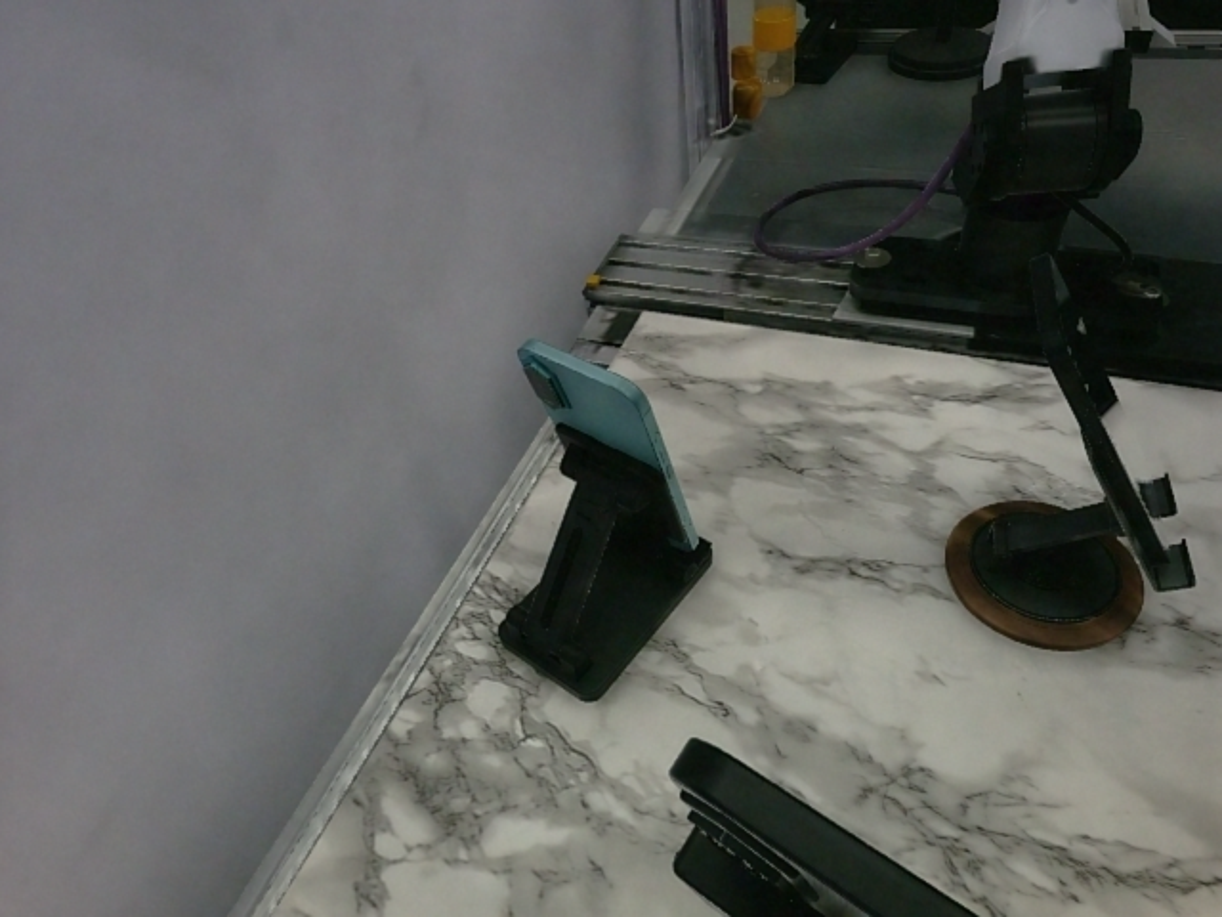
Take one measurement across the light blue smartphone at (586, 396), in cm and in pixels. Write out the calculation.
Real span ≈ 10.6 cm
Opposite edges: (529, 338), (683, 495)
Span in pixels = √((683 - 529)² + (495 - 338)²) = 220 px
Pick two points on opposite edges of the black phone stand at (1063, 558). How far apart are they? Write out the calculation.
Real span ≈ 8.8 cm
Opposite edges: (1020, 500), (1120, 635)
Span in pixels = √((1120 - 1020)² + (635 - 500)²) = 168 px
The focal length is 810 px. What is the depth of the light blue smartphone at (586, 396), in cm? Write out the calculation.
Distance = focal length × real span / span in pixels = 810 × 10.6 / 220 = 39.0 cm
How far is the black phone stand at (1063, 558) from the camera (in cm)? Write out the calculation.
Distance = focal length × real span / span in pixels = 810 × 8.8 / 168 = 42.4 cm
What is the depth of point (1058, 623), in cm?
40.2
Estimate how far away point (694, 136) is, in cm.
84.4
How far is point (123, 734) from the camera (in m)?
0.32
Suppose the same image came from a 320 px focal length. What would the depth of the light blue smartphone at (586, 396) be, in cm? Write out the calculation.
Distance = focal length × real span / span in pixels = 320 × 10.6 / 220 = 15.4 cm
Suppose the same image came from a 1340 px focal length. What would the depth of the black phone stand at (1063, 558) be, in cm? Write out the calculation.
Distance = focal length × real span / span in pixels = 1340 × 8.8 / 168 = 70.2 cm
